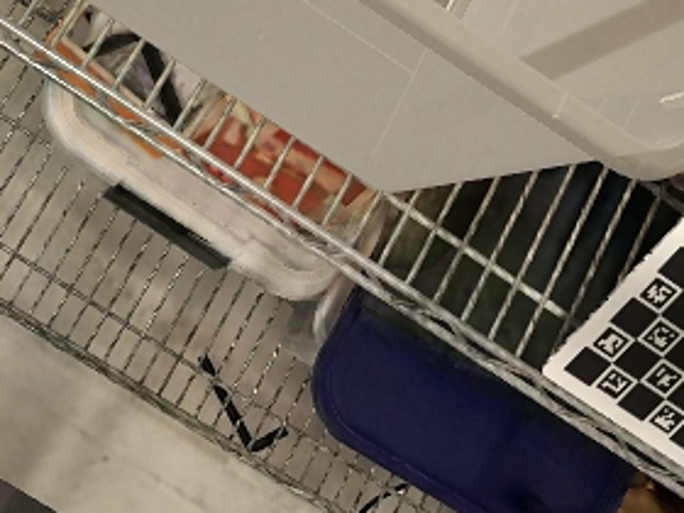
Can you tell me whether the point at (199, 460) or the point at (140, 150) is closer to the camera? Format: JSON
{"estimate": "point at (140, 150)"}
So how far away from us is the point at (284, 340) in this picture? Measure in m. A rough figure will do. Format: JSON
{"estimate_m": 1.5}
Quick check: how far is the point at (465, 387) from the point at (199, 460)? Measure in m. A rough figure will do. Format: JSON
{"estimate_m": 0.4}
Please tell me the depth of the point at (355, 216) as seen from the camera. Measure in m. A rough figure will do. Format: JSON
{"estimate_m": 1.3}
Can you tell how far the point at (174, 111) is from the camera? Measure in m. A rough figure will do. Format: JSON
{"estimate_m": 1.2}
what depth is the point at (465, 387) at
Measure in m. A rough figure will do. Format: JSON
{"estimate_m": 1.3}
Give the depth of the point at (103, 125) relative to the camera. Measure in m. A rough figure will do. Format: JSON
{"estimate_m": 1.3}
